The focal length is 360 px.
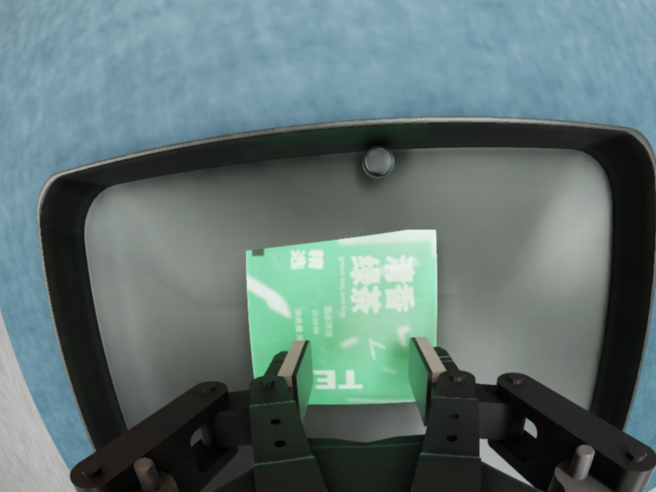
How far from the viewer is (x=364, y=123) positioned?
0.125 metres

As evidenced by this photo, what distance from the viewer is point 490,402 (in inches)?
3.72

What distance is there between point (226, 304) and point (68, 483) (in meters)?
1.800

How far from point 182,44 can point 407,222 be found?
0.491 ft

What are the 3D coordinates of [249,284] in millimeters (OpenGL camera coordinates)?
(-37, -18, -168)

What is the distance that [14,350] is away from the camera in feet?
0.639

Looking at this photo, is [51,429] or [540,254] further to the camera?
[51,429]

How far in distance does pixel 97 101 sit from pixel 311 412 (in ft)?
0.698

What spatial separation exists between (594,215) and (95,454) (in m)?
0.222

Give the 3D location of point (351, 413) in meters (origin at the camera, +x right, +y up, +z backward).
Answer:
(0.012, -0.089, -0.178)

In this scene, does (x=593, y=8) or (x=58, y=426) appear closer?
(x=593, y=8)

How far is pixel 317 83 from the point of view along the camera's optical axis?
0.161 meters

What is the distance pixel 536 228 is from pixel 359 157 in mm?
93

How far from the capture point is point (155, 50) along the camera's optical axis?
0.164 meters

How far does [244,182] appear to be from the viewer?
0.527 ft

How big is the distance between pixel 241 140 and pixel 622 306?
0.199 m

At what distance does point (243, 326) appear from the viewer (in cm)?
17.6

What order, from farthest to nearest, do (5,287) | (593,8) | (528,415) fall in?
(5,287) → (593,8) → (528,415)

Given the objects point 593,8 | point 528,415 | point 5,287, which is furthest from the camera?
point 5,287

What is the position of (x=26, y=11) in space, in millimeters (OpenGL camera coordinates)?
(-228, 177, -164)

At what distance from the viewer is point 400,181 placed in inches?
6.17

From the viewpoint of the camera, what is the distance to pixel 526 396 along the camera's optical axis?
86 millimetres

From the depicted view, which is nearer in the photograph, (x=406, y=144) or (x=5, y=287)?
(x=406, y=144)
